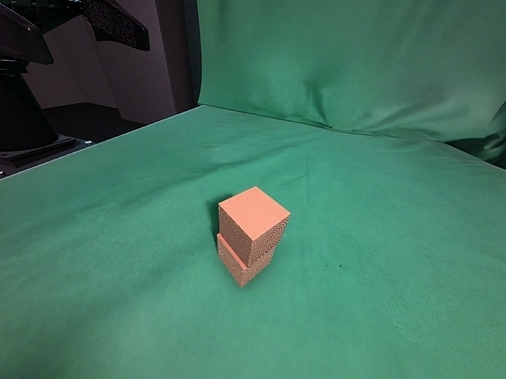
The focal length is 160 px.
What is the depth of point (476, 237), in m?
0.18
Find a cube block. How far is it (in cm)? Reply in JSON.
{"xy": [244, 223], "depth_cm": 8.1}
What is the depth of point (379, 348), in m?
0.09
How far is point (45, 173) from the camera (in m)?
0.18
